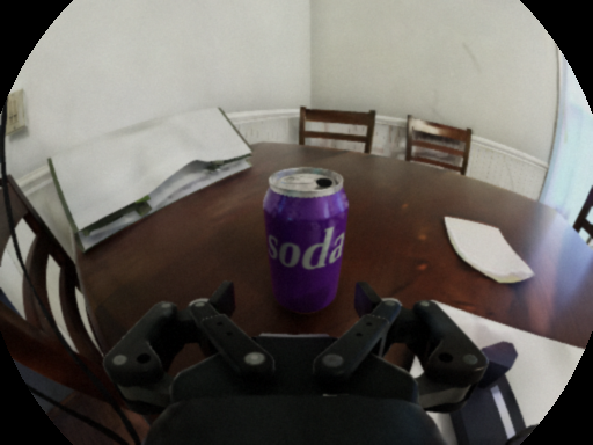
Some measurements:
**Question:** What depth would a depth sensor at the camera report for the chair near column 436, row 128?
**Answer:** roughly 103 centimeters

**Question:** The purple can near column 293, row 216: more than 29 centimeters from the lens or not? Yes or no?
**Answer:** no

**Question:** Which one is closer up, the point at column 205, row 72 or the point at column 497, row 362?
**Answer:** the point at column 497, row 362

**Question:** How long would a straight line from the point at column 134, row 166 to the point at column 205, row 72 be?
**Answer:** roughly 61 centimeters

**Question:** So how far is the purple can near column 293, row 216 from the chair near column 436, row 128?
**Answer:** roughly 134 centimeters

